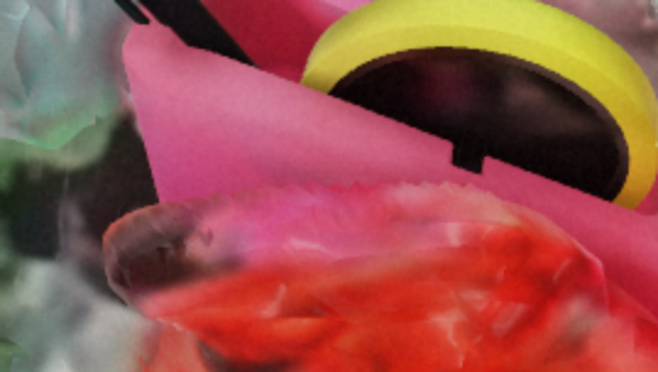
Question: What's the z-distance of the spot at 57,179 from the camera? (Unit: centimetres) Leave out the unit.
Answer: 29.6

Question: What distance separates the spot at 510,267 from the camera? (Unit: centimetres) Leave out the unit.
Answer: 20.2

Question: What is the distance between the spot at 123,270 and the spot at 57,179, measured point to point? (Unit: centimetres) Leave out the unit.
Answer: 8.1

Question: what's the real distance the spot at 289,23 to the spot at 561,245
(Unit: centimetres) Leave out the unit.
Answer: 9.5

